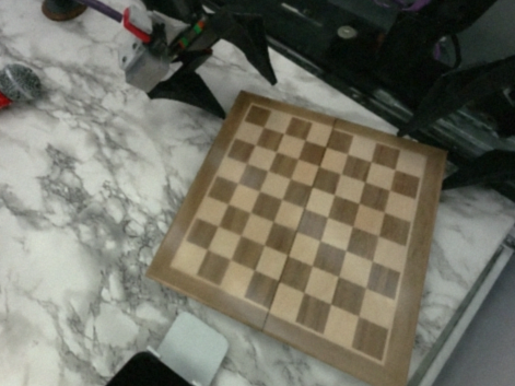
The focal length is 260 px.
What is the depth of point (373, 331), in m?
0.270
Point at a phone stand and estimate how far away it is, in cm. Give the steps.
Location: (184, 339)
Endpoints: (168, 330), (217, 368)
Size in pixels = √((217 − 168)² + (368 − 330)²) = 62 px
Actual size ≈ 6.7 cm
Depth = focal length × actual size / size in pixels = 260 × 6.7 / 62 = 28.1 cm
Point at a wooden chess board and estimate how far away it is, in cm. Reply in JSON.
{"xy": [284, 176], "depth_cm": 33.7}
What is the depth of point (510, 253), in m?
0.328
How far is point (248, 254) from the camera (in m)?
0.305
